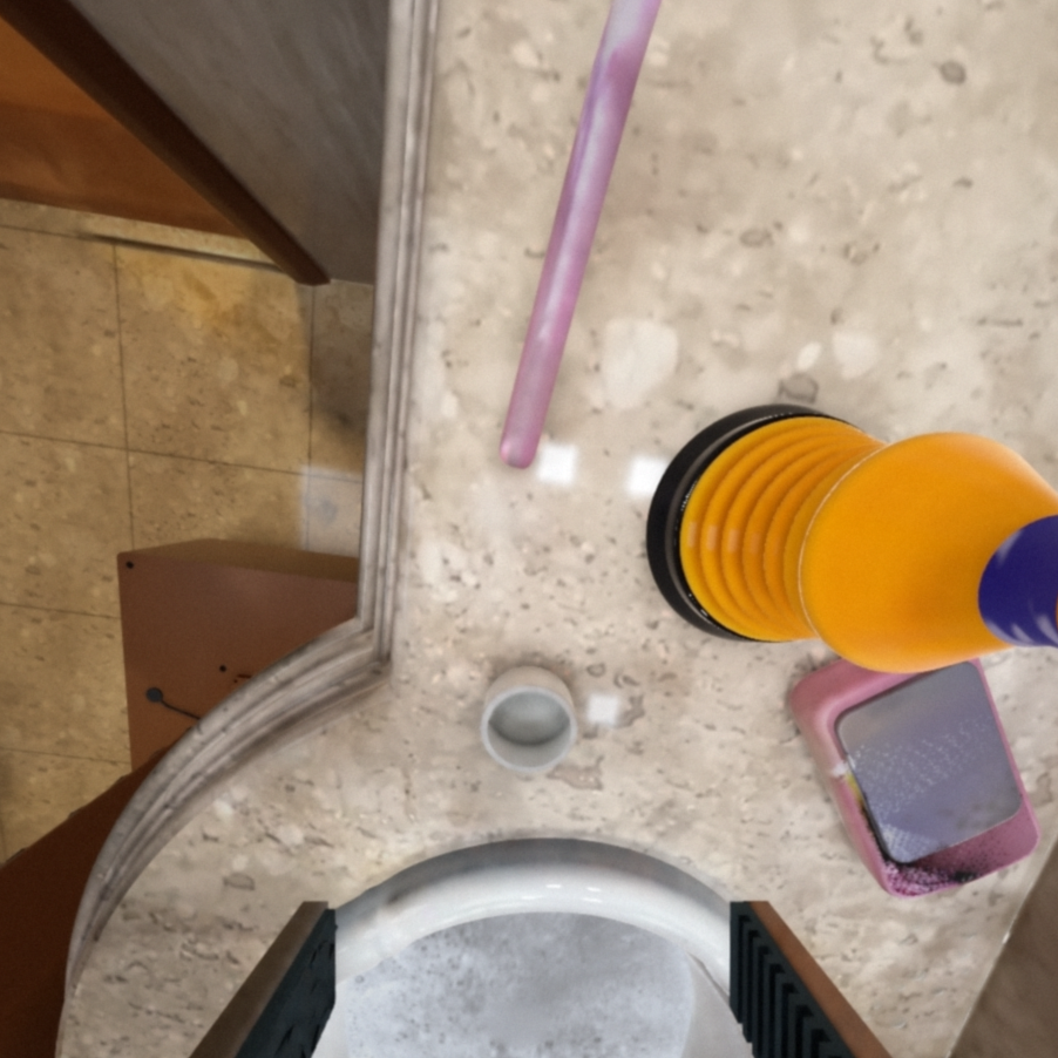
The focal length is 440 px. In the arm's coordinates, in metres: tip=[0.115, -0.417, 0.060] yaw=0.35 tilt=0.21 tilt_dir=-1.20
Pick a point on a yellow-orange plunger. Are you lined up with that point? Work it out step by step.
Yellow-orange plunger: at (828, 568)
Going straight down, the gripper lands at: (529, 713)
Error right in the image ~ 0.071 m
Error up in the image ~ 0.084 m
Image right, in the arm's axes = (cos(yaw), sin(yaw)) = (cos(0.35), sin(0.35)) = (0.939, 0.343)
Image up, in the arm's axes = (-sin(yaw), cos(yaw)) = (-0.343, 0.939)
Move = error right * image right + error up * image up = 0.071 * (0.939, 0.343) + 0.084 * (-0.343, 0.939) = (0.038, 0.103) m
New position = tip + move = (0.115, -0.417) + (0.038, 0.103) = (0.153, -0.314) m
Distance to move = sqrt(0.038**2 + 0.103**2) = 0.110 m
Lined up (within 0.02 m)? 0.110 >= 0.02, so no
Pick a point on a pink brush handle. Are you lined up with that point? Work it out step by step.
Pink brush handle: at (629, 52)
Going straight down, the gripper lands at: (529, 713)
Error right in the image ~ 0.026 m
Error up in the image ~ 0.218 m
Image right, in the arm's axes = (cos(yaw), sin(yaw)) = (cos(0.35), sin(0.35)) = (0.939, 0.343)
Image up, in the arm's axes = (-sin(yaw), cos(yaw)) = (-0.343, 0.939)
Move = error right * image right + error up * image up = 0.026 * (0.939, 0.343) + 0.218 * (-0.343, 0.939) = (-0.050, 0.214) m
New position = tip + move = (0.115, -0.417) + (-0.050, 0.214) = (0.065, -0.203) m
Distance to move = sqrt((-0.050)**2 + 0.214**2) = 0.220 m
Lined up (within 0.02 m)? 0.220 >= 0.02, so no
